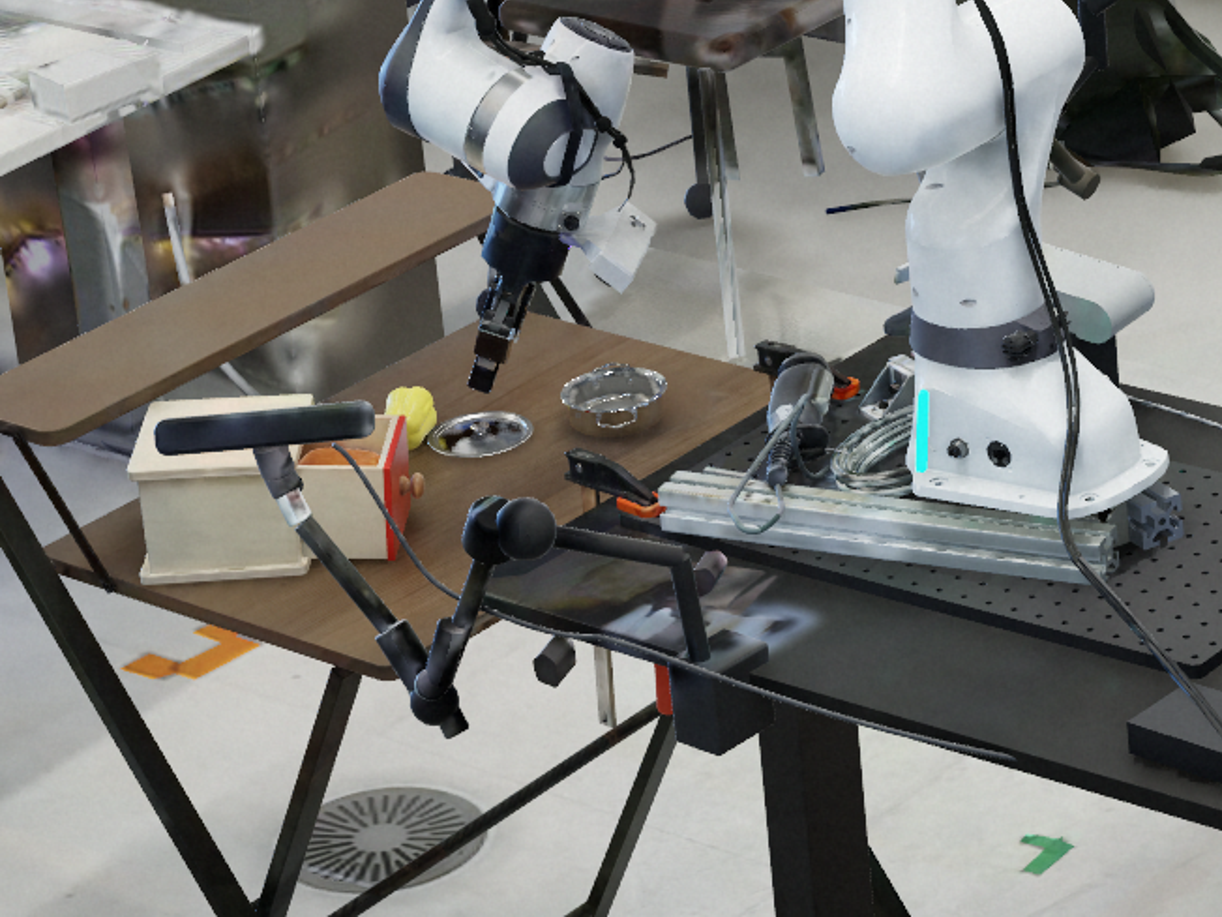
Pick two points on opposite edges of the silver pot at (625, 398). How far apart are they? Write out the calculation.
Physical size ≈ 9.4 cm
Opposite edges: (562, 399), (663, 399)
Size in the image = 663 − 562 = 101 px
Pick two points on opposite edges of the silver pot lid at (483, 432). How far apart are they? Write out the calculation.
Physical size ≈ 9.9 cm
Opposite edges: (427, 441), (532, 426)
Size in the image = √((532 − 427)² + (441 − 426)²) = 106 px
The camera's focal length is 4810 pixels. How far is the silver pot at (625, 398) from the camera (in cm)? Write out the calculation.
Depth = focal length × physical size / size in the image = 4810 × 9.4 / 101 = 447.7 cm
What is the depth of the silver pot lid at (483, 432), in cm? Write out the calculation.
Depth = focal length × physical size / size in the image = 4810 × 9.9 / 106 = 449.2 cm
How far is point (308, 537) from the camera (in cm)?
381.4
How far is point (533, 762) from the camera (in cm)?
539.0
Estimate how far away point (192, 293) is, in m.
4.54
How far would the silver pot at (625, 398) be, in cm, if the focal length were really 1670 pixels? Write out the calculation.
Depth = focal length × physical size / size in the image = 1670 × 9.4 / 101 = 155.4 cm
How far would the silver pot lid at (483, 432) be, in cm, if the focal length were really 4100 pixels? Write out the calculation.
Depth = focal length × physical size / size in the image = 4100 × 9.9 / 106 = 382.9 cm
